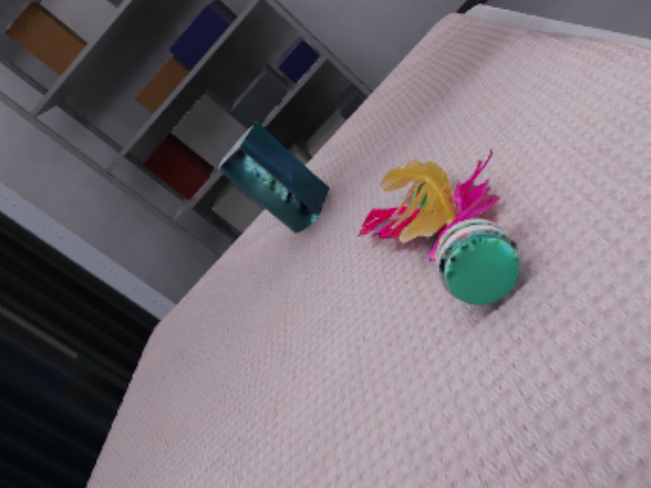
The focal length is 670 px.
I'd like the distance from the camera to the spot at (430, 182). (Unit: inches) Round it.
Answer:
17 in
depth check: the teal case @ (267, 180) beyond the colourful feather shuttlecock @ (470, 252)? Return a boolean.
Answer:
true
Depth check: which is nearer the camera, the spot at (299, 190) or the spot at (525, 296)?
Answer:
the spot at (525, 296)
How much distance separates the camera from the spot at (385, 297)? (Unit: inches) Round it.
Answer:
17 in
